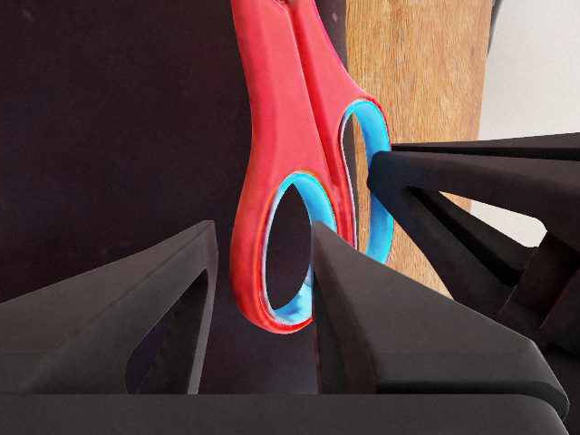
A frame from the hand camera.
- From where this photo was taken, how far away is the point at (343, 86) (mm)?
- 122 mm
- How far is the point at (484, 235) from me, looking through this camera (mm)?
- 150 mm
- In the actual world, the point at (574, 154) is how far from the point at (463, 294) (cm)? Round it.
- 5 cm
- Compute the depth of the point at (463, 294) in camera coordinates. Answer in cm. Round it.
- 14 cm
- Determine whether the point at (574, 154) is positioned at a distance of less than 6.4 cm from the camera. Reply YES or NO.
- NO
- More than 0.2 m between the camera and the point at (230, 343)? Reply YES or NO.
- NO
